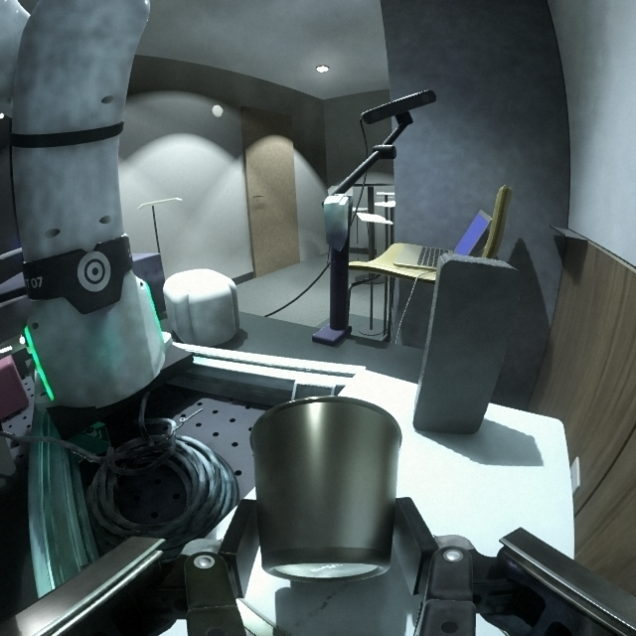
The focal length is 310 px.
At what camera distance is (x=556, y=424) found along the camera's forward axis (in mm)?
202

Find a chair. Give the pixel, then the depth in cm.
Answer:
[391,269], 89.5 cm

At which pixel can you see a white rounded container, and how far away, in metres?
(202, 310), 0.431 metres

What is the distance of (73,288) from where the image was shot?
0.665 ft

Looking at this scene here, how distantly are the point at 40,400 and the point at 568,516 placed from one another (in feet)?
1.458

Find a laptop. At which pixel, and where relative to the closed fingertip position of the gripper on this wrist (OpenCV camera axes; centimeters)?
[429, 262], offset (37.0, -26.4, 88.0)

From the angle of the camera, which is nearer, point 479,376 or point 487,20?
point 479,376

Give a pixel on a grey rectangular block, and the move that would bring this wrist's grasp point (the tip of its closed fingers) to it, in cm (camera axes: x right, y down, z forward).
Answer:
(494, 289), offset (10.0, -9.7, 5.2)

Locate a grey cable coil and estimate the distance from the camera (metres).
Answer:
(192,518), 0.172 metres

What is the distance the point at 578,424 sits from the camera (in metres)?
0.503

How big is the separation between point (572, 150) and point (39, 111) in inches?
53.18

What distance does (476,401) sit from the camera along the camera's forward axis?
194mm

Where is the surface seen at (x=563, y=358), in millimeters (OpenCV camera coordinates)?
(783, 128, 778)

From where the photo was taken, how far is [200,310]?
0.430 metres

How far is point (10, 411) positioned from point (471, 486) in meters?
0.512

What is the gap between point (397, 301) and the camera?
1.450 m

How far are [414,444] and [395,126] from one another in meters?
1.337

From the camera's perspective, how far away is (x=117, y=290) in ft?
0.788

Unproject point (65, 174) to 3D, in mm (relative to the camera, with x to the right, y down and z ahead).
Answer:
(-200, -114, 173)

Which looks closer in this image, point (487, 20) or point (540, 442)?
point (540, 442)

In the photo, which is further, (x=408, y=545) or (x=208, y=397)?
(x=208, y=397)

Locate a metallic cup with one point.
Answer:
(332, 536)

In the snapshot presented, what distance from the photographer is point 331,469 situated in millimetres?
98
